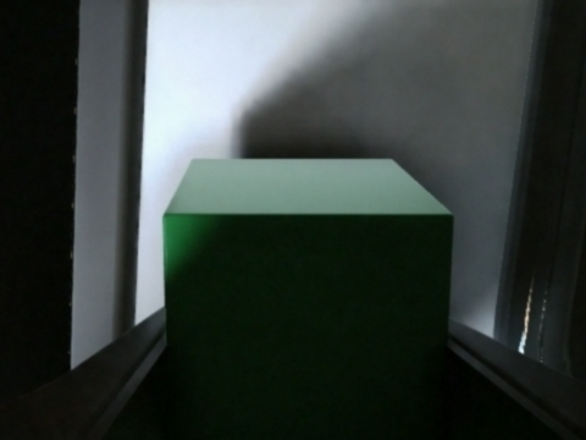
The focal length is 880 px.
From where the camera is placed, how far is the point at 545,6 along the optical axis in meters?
0.118

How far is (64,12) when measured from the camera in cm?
11.5

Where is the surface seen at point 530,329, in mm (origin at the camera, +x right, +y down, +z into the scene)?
(33, 15, 125)

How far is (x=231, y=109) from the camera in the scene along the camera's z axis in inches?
4.80

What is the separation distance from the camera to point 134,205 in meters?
0.124

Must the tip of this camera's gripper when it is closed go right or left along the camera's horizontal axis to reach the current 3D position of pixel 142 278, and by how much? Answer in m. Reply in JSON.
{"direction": "left", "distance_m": 0.021}

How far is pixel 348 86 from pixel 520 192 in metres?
0.028

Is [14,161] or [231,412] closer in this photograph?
[231,412]

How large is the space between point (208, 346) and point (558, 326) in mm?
62

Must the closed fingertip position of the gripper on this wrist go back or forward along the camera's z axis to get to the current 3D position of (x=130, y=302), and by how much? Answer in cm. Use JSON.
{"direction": "forward", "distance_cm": 1.9}

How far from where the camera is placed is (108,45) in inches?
4.57

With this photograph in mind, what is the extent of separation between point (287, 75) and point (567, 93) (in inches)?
1.47

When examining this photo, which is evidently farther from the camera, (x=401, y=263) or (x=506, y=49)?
(x=506, y=49)

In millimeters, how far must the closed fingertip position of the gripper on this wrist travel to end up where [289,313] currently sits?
26

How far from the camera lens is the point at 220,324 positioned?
82 mm

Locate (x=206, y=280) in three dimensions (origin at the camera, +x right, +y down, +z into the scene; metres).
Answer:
(-0.008, 0.006, 0.081)

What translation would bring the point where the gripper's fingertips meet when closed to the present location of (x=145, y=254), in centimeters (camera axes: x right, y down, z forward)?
(-2.0, -0.9, 1.9)

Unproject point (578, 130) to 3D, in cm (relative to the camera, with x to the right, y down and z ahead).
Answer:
(3.8, -1.2, 11.8)

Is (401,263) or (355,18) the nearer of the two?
(401,263)

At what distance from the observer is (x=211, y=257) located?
81 mm

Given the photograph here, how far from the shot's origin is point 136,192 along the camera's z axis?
4.87 inches

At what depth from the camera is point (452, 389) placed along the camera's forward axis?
81 millimetres

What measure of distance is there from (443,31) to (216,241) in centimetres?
5.6

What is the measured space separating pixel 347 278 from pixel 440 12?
0.053 m
